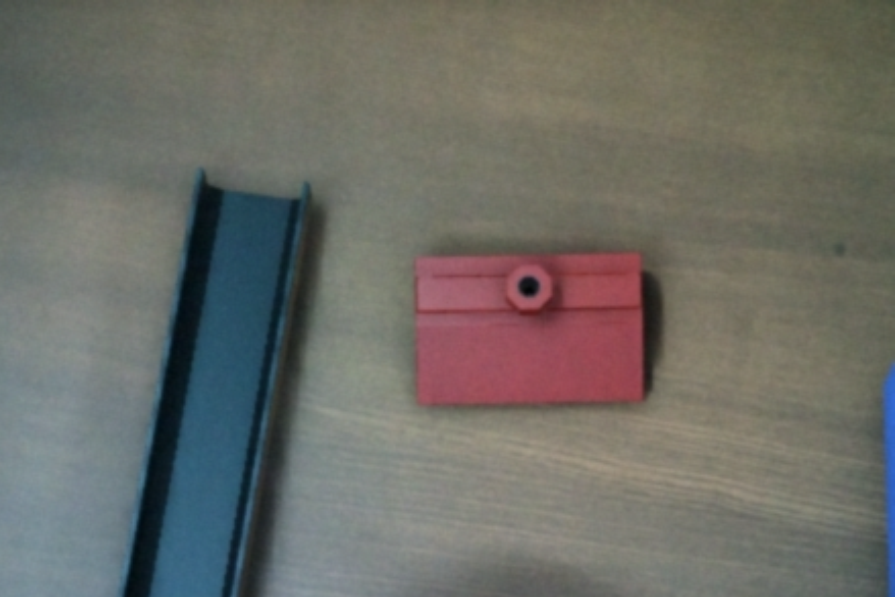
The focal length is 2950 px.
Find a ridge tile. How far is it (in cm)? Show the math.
Pixel: (476, 322)
Opposite edges: (416, 331), (641, 326)
Size in the image = √((641 - 416)² + (331 - 326)²) = 225 px
True size ≈ 10.9 cm
Distance = focal length · true size / size in the image = 2950 · 10.9 / 225 = 142.9 cm
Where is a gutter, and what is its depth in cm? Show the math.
Pixel: (257, 288)
Opposite edges: (153, 406), (272, 428)
Size in the image = √((272 - 153)² + (428 - 406)²) = 121 px
True size ≈ 5.9 cm
Distance = focal length · true size / size in the image = 2950 · 5.9 / 121 = 143.8 cm
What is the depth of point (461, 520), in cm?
142.8
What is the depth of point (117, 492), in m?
1.439
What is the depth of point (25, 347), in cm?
146.3
